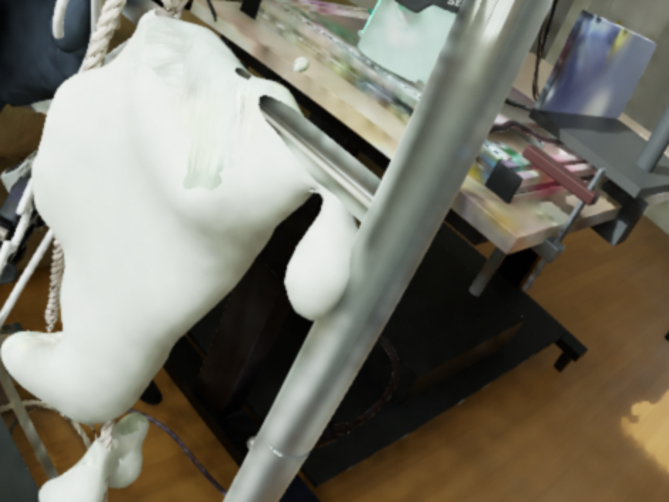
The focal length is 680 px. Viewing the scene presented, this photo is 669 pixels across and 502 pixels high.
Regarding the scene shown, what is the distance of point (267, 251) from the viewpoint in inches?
39.65

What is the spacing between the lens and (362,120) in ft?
2.694

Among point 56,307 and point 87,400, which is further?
point 56,307

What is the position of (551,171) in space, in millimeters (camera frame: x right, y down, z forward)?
(256, -93, 771)

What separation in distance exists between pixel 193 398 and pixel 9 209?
55.3 centimetres

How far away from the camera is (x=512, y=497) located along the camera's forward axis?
1448mm

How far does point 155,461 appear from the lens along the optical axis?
1.151m

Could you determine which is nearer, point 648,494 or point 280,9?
point 280,9

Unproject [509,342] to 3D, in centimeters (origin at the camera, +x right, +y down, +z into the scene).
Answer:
(45.3, 22.9, 170.9)

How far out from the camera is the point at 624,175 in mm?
881

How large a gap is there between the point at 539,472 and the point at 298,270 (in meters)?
1.495

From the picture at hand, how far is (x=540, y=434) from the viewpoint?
1677 millimetres

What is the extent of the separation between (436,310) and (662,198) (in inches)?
21.82

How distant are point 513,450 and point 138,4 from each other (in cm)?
148.0

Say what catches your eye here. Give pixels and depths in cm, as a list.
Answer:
- clothes rack [418,211]: 22.9 cm

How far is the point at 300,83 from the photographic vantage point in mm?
877

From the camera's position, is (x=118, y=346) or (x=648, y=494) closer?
(x=118, y=346)

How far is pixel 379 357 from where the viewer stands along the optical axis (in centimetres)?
135.0
